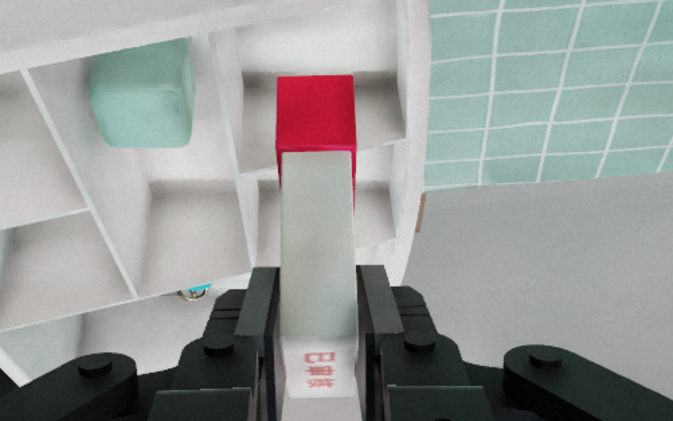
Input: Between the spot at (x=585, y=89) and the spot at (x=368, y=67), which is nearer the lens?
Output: spot at (x=368, y=67)
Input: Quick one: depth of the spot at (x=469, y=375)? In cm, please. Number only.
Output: 11.7
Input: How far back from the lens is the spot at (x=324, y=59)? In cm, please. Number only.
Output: 22.3
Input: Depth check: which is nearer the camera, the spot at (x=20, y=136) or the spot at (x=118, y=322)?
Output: spot at (x=20, y=136)
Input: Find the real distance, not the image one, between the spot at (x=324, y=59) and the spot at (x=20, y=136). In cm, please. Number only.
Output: 9.5
